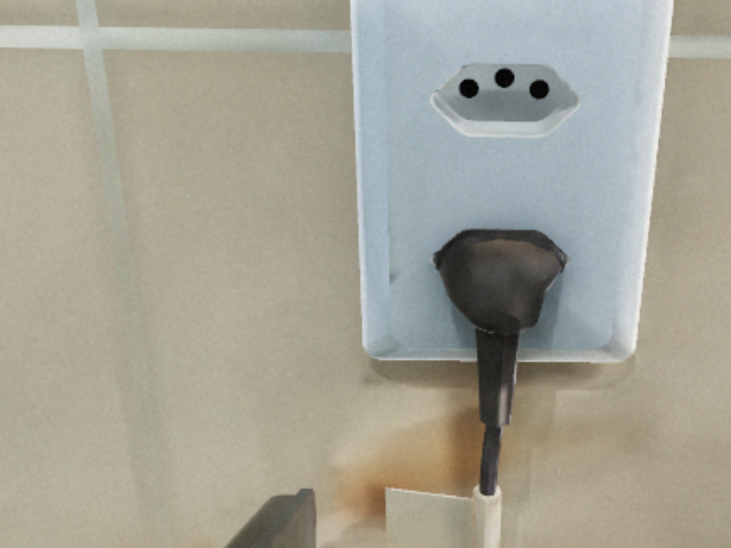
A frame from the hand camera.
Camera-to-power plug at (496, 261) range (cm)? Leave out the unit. 23.5
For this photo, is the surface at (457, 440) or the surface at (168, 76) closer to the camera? surface at (168, 76)
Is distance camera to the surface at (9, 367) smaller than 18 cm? No
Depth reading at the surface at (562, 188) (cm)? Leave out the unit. 23.5
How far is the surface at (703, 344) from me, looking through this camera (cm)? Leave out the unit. 26.8
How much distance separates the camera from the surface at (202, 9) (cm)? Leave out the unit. 23.6
